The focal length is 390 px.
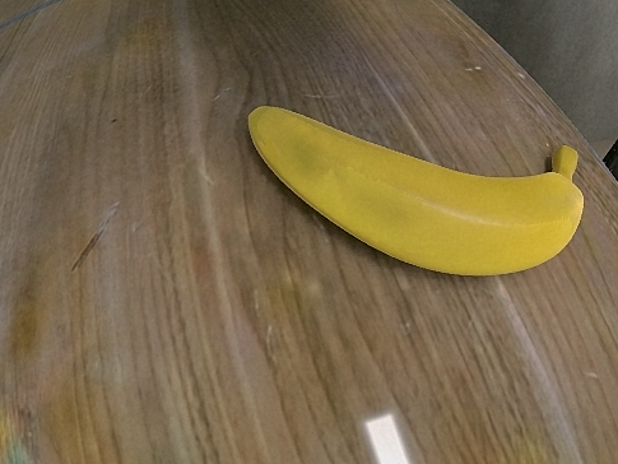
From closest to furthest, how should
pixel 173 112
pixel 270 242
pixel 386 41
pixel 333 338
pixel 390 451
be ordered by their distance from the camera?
pixel 390 451
pixel 333 338
pixel 270 242
pixel 173 112
pixel 386 41

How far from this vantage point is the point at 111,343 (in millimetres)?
140

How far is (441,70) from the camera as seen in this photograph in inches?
8.80

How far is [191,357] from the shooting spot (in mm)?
137

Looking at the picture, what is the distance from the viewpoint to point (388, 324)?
0.465 ft

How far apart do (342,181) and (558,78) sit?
126.5 cm

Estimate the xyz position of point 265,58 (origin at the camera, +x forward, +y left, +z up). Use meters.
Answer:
(0.233, 0.029, 0.111)

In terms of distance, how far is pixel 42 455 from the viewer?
115mm

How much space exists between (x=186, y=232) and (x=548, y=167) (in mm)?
184

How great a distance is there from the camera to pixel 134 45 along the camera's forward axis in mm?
256

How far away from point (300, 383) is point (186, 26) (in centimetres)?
26.6

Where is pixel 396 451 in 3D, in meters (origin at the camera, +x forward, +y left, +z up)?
(0.117, -0.029, -0.075)

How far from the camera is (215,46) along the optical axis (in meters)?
0.245

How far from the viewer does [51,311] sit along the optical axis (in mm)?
148

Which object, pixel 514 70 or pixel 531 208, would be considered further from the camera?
pixel 514 70

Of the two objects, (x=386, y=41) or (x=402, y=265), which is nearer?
(x=402, y=265)

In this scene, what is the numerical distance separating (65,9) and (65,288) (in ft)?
1.148

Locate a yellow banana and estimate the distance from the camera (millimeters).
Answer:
(422, 224), 126 millimeters
